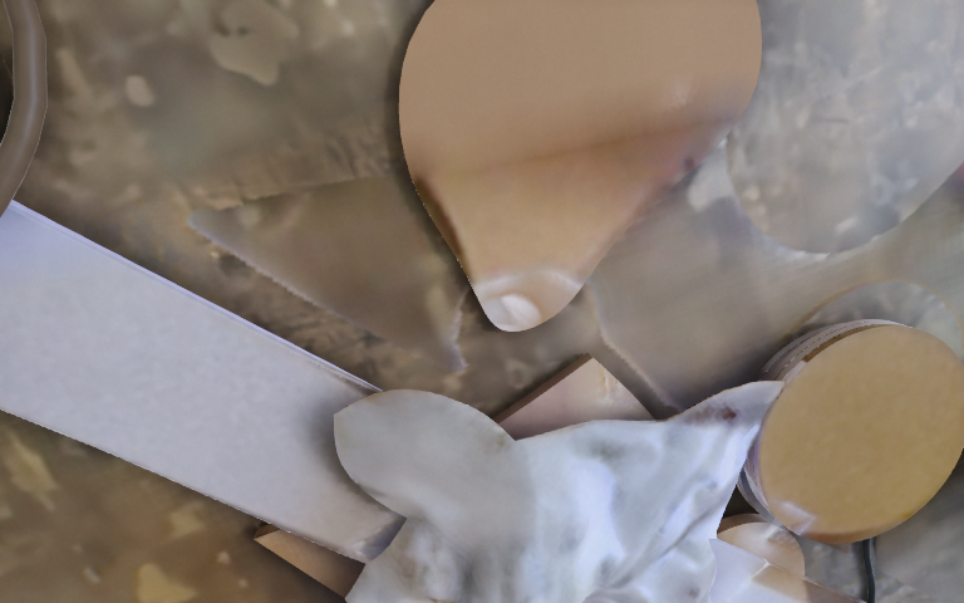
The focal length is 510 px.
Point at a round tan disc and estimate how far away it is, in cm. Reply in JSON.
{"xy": [854, 483], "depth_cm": 20.9}
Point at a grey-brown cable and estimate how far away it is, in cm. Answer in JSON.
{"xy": [21, 116], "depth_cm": 13.1}
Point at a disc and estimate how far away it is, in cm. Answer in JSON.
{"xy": [786, 361], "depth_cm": 20.0}
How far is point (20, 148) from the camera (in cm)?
13.2
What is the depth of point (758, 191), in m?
0.191
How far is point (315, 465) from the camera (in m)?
0.172
